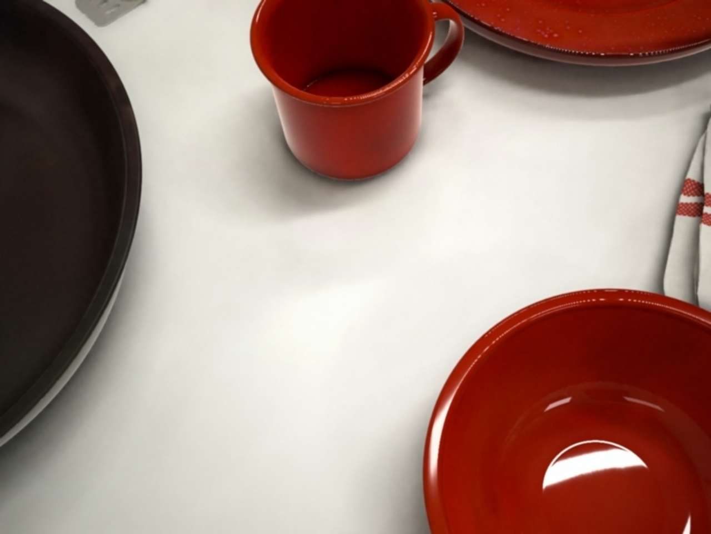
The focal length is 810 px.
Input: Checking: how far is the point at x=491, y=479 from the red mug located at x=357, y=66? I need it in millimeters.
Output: 253
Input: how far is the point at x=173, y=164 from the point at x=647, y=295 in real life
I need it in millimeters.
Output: 269
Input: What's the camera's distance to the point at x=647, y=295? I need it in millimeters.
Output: 352
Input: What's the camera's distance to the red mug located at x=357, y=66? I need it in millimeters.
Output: 485
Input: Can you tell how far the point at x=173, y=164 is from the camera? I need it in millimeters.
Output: 468
